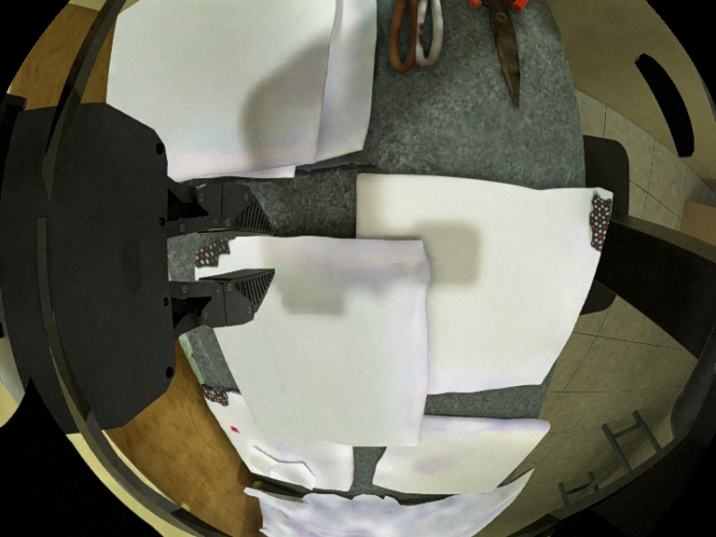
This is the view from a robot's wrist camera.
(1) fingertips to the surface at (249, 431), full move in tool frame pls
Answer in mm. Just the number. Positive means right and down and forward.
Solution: -112, 295, 139
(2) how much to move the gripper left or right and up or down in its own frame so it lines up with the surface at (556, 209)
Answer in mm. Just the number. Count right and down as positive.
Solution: 263, -43
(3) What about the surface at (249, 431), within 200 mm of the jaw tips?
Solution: no
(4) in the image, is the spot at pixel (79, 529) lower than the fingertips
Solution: yes
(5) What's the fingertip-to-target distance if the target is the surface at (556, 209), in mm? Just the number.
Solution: 268
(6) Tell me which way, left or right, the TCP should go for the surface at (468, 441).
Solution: right
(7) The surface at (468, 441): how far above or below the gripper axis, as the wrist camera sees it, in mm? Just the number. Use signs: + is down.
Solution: 272
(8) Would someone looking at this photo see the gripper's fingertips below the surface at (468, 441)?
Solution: no
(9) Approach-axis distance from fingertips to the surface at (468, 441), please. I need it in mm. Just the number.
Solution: 108
